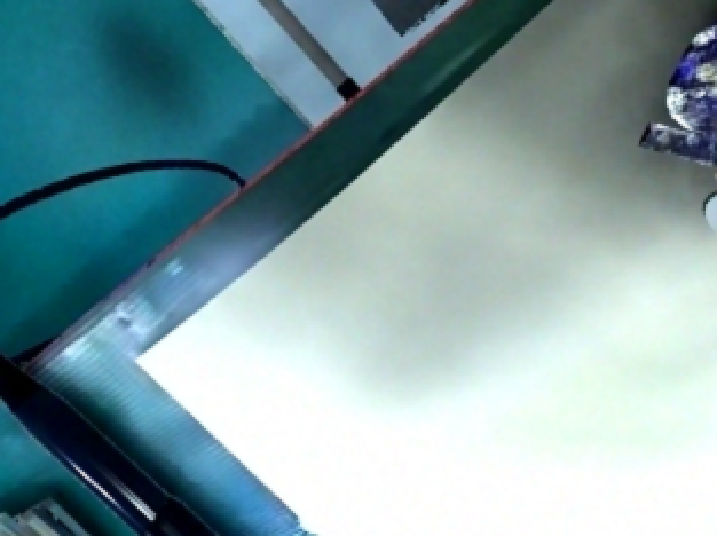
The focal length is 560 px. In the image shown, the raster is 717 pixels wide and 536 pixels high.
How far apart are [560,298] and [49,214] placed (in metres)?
0.583

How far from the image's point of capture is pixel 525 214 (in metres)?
0.146

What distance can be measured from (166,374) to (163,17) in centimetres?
41.0

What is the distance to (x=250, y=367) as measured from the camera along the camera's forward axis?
0.180 metres

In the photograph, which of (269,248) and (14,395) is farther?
(14,395)

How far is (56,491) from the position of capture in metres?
0.222

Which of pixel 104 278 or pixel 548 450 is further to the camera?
pixel 104 278

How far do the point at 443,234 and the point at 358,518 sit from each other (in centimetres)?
10.6

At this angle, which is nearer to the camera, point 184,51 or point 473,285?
point 473,285

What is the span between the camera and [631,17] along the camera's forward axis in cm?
12.3

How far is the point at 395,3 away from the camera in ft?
1.542

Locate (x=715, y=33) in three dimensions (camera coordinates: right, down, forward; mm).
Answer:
(72, -48, 111)

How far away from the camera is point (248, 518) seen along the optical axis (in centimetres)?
21.0

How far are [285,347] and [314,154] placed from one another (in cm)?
6.1

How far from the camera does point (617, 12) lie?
0.123m

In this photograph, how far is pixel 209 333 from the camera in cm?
17.7

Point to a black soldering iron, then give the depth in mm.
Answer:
(117, 482), 195 mm

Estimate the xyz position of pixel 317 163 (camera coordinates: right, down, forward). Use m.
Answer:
(-0.011, -0.029, 0.151)
